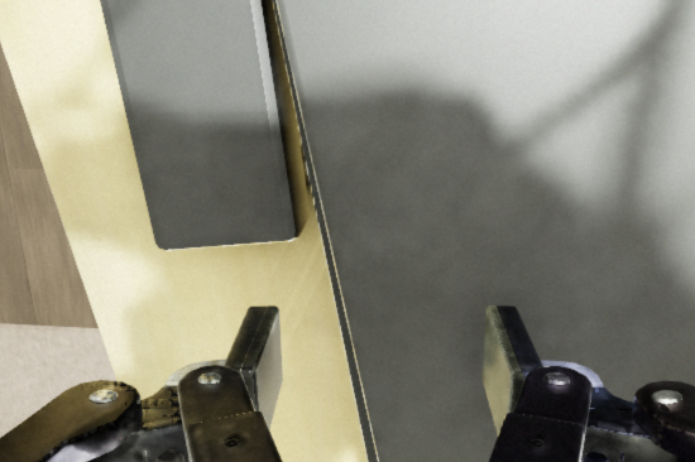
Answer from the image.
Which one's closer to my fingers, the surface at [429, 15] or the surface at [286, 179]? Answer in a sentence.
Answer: The surface at [429, 15] is nearer.
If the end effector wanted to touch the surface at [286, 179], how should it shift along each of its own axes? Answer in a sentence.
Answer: Go 3.8 cm left, 2.0 cm up and 11.7 cm forward.
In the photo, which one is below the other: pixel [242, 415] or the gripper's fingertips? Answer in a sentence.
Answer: In the photo, pixel [242, 415] is below the gripper's fingertips.
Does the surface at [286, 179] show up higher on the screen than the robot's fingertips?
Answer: Yes.
